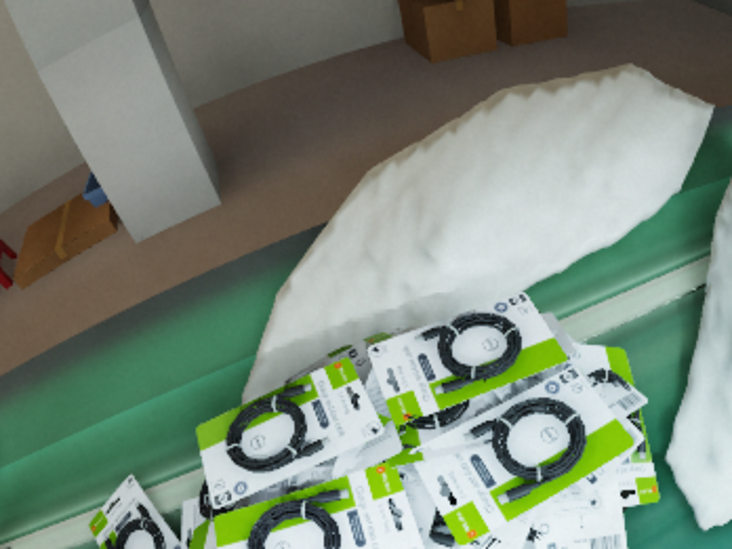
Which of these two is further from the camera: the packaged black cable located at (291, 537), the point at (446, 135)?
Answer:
The point at (446, 135).
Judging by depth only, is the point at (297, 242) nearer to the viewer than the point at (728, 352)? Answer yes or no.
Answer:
No.
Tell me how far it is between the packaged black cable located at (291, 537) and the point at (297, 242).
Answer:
0.562 m.
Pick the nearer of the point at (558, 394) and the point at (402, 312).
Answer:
The point at (558, 394).
